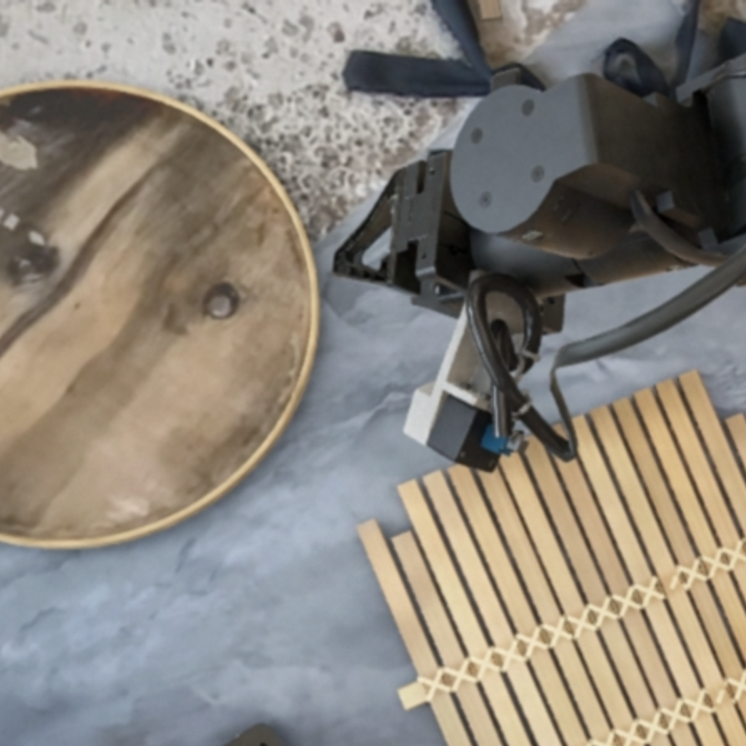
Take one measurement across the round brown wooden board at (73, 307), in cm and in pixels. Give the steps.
True size: about 30.8 cm
Opposite edges: (28, 547), (116, 83)
Apparent size = sqrt((116 - 28)^2 + (547 - 83)^2) = 472 px
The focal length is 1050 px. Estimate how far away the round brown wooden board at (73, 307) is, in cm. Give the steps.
Depth = focal length * true size / apparent size = 1050 * 30.8 / 472 = 68.5 cm
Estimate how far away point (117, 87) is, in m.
0.69
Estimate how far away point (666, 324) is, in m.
0.38
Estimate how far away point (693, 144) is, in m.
0.44
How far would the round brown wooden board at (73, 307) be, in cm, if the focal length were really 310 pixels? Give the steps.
Depth = focal length * true size / apparent size = 310 * 30.8 / 472 = 20.2 cm
